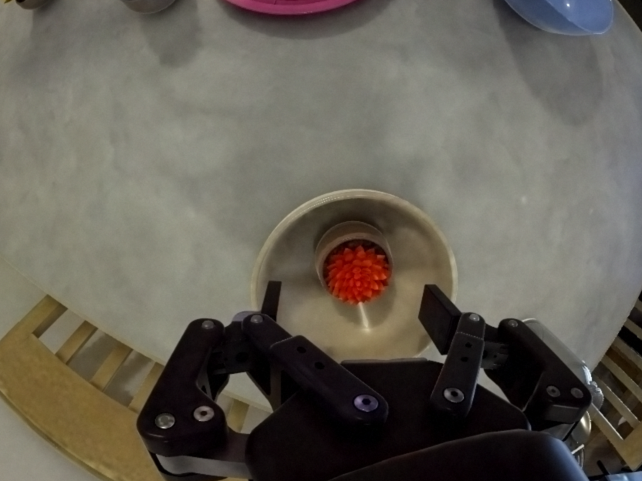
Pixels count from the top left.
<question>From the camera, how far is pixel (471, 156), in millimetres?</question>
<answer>I'd estimate 251 mm.</answer>
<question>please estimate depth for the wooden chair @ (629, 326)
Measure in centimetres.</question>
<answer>I'd say 51.9 cm.</answer>
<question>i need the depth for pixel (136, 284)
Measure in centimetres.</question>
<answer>The depth is 28.2 cm.</answer>
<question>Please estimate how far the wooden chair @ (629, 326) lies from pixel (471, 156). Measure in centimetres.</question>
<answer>Approximately 85.6 cm.</answer>
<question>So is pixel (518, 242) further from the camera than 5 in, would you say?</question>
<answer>Yep.</answer>
